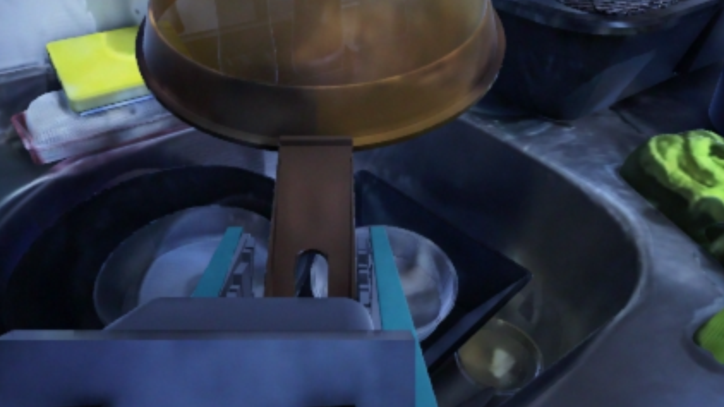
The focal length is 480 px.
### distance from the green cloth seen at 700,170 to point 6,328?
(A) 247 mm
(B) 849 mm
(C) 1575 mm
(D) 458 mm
(D) 458 mm

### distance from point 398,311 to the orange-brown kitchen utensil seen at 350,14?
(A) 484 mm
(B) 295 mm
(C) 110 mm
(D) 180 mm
(C) 110 mm

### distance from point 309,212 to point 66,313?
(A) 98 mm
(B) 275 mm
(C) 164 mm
(B) 275 mm

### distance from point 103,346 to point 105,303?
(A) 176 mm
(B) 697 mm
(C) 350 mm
(C) 350 mm

